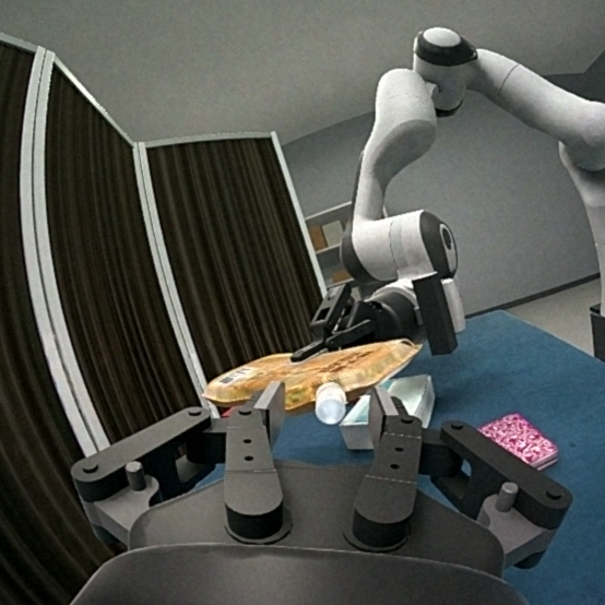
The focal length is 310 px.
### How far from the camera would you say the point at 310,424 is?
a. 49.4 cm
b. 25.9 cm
a. 49.4 cm

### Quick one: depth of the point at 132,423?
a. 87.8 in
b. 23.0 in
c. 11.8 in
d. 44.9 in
b. 23.0 in

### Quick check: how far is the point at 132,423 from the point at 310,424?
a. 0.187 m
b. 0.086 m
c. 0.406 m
c. 0.406 m

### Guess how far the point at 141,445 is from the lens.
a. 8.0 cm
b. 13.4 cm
a. 8.0 cm

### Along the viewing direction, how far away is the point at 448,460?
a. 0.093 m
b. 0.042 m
a. 0.093 m

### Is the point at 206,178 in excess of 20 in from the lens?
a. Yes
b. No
a. Yes

